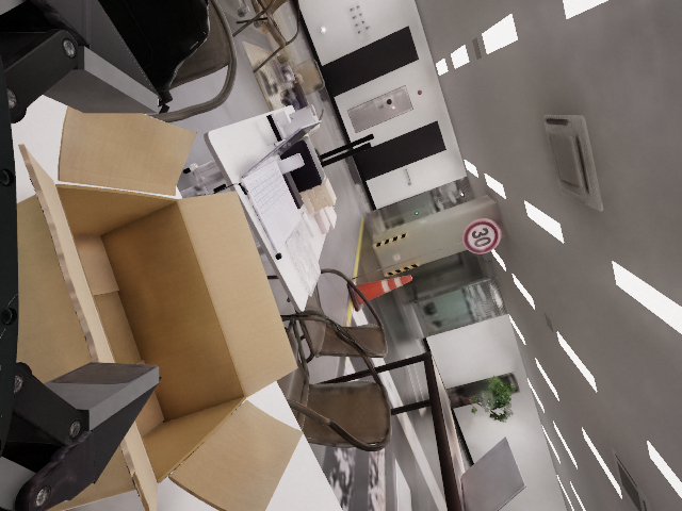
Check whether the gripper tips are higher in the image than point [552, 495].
yes
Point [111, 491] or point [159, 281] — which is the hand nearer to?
point [111, 491]
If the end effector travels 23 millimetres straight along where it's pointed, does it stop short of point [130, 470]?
yes
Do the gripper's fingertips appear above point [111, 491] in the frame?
yes
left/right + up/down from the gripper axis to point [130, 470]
left: 38 millimetres and down: 123 millimetres
